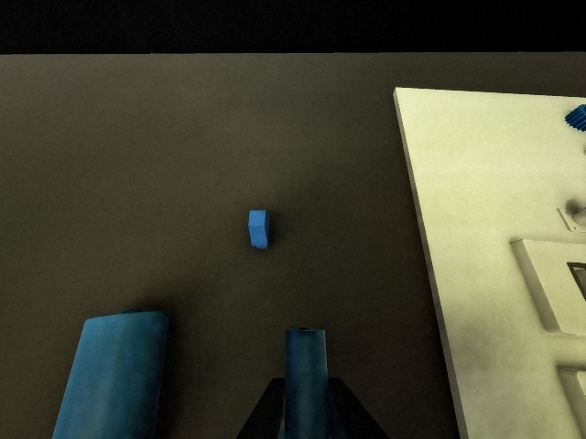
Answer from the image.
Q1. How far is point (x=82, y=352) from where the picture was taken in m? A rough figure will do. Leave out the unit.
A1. 0.08

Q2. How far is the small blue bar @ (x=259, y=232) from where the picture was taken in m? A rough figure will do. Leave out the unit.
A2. 0.12

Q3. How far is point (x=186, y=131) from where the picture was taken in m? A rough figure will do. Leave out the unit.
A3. 0.19

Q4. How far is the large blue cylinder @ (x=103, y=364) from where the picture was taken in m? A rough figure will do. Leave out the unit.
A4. 0.08

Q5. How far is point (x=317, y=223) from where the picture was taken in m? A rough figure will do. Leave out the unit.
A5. 0.14

